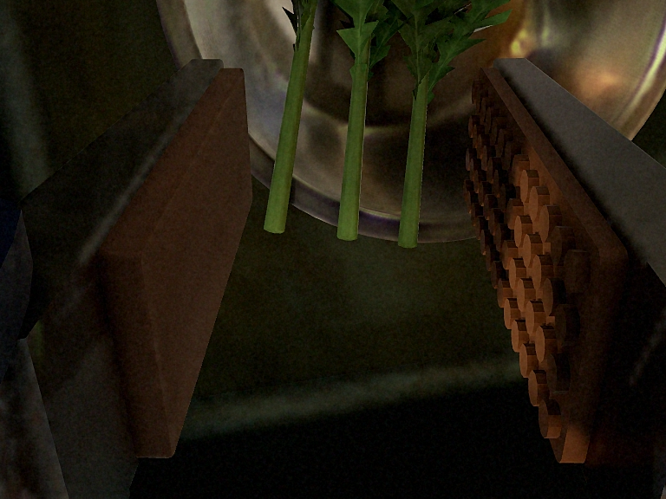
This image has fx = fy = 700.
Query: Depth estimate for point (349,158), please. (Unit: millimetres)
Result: Its depth is about 294 mm.
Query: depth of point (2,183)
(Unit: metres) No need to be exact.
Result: Approximately 0.33 m.
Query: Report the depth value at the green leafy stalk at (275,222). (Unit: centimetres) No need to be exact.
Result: The camera is 28 cm from the green leafy stalk at (275,222).
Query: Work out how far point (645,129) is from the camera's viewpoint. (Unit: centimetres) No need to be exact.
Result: It's 42 cm away.
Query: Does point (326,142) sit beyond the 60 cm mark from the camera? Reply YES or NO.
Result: NO
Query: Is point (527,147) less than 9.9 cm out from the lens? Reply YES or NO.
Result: YES
